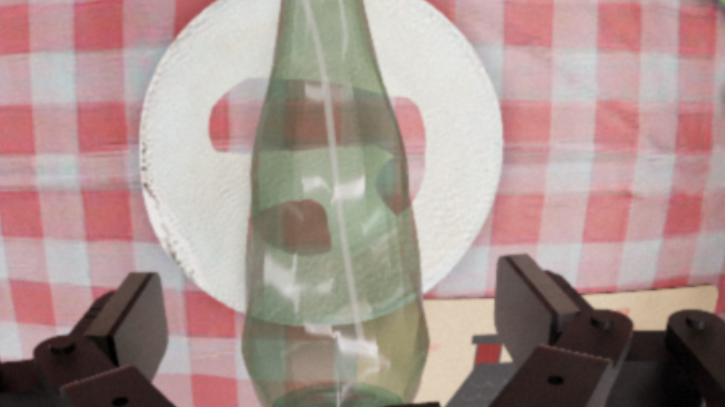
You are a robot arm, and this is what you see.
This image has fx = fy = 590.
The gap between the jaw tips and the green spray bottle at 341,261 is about 9.8 centimetres.
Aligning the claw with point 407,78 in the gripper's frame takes 4.8 centimetres to the right and 4.3 centimetres up.
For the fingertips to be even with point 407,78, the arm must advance 18.4 centimetres.
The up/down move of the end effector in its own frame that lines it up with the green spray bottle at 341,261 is 2.8 centimetres down.
